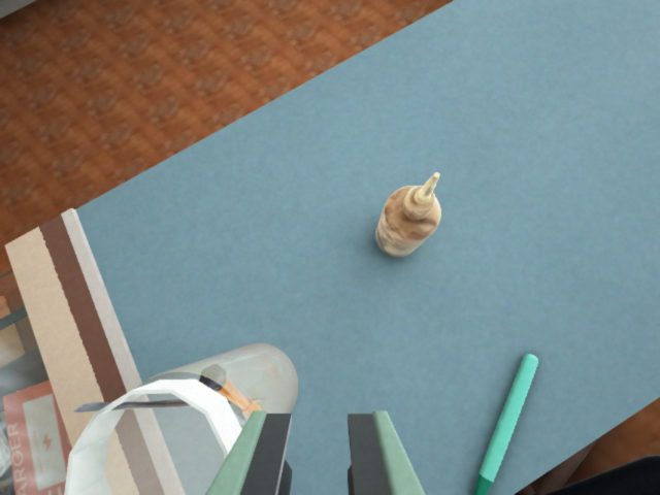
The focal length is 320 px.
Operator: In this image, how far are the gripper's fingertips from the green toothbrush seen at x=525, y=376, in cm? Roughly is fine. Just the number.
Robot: 22
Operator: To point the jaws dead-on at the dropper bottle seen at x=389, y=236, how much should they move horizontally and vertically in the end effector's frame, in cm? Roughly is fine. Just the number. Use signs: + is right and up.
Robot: 5, 6
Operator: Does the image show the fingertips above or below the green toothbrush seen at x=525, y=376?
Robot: below
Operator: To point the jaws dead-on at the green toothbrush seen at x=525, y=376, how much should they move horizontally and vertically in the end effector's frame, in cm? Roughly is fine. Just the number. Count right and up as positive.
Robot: 16, -5
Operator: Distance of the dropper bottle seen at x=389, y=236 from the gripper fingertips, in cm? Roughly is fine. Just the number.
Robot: 16
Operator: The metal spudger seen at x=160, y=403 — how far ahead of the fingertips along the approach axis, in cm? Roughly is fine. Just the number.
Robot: 5
